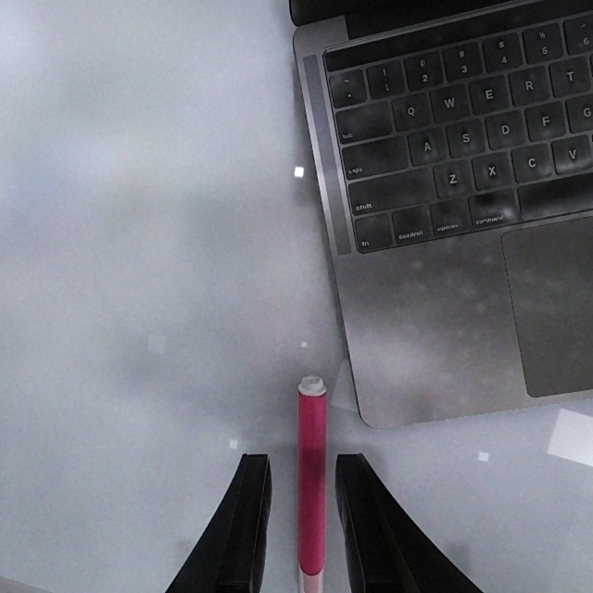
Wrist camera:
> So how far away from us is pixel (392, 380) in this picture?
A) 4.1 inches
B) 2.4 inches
A) 4.1 inches
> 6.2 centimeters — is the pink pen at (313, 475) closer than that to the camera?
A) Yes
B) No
B) No
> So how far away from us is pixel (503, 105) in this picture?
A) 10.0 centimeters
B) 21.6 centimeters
A) 10.0 centimeters
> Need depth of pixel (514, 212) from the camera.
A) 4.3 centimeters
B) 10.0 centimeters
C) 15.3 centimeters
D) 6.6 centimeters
B) 10.0 centimeters
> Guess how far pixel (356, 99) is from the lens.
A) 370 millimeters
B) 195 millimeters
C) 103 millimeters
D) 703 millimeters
C) 103 millimeters
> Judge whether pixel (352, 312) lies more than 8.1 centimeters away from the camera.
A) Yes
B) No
A) Yes
